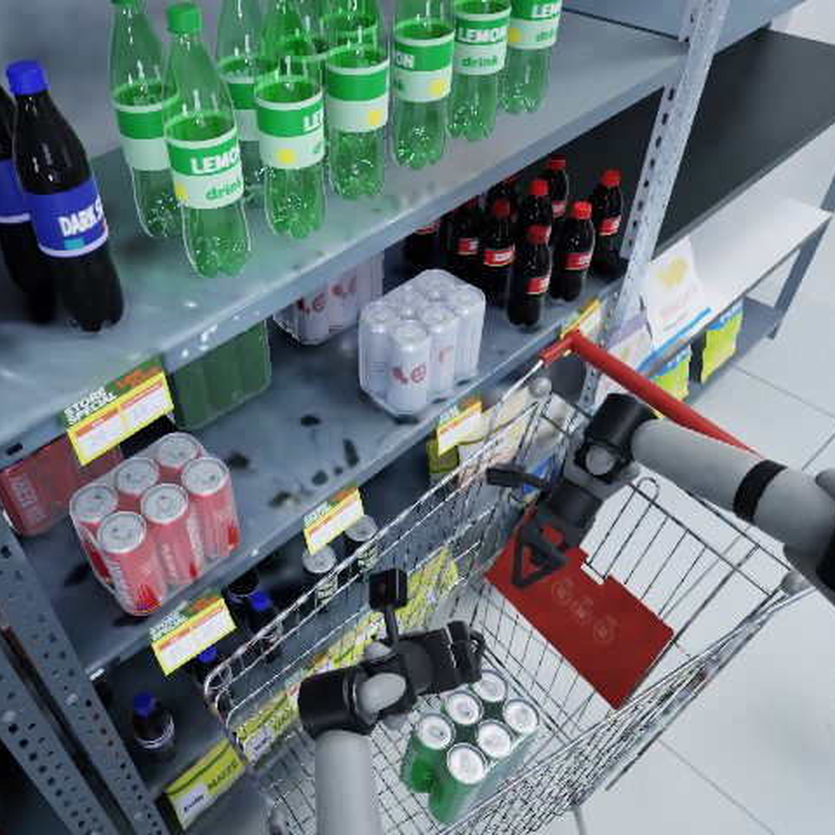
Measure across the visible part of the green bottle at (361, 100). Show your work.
True size ≈ 6.2 cm
Endpoints: (327, 100), (387, 100)
Size in the image = 387 − 327 = 60 px
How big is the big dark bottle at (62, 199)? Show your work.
True size ≈ 20.6 cm
Endpoints: (27, 94), (104, 323)
Size in the image = √((104 − 27)² + (323 − 94)²) = 242 px
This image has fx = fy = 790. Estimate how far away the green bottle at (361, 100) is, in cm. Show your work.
Depth = focal length × true size / size in the image = 790 × 6.2 / 60 = 81.6 cm
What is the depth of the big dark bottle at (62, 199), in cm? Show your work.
Depth = focal length × true size / size in the image = 790 × 20.6 / 242 = 67.2 cm
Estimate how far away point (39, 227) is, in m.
0.661
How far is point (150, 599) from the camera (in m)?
0.933
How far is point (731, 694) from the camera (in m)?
1.742
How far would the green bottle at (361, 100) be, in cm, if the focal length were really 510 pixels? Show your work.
Depth = focal length × true size / size in the image = 510 × 6.2 / 60 = 52.7 cm
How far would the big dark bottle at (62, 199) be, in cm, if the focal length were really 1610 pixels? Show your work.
Depth = focal length × true size / size in the image = 1610 × 20.6 / 242 = 137.0 cm
